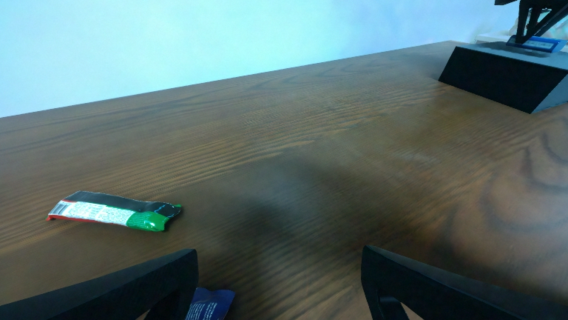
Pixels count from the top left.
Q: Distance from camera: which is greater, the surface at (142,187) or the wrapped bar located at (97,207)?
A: the surface at (142,187)
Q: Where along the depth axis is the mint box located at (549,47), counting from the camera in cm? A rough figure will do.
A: 38 centimetres
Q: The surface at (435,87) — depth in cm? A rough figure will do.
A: 49 centimetres
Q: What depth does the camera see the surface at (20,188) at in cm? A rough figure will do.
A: 23 centimetres
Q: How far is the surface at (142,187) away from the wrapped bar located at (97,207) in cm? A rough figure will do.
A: 5 centimetres
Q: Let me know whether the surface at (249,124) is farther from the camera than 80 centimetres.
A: no
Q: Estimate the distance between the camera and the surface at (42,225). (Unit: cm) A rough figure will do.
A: 20 centimetres
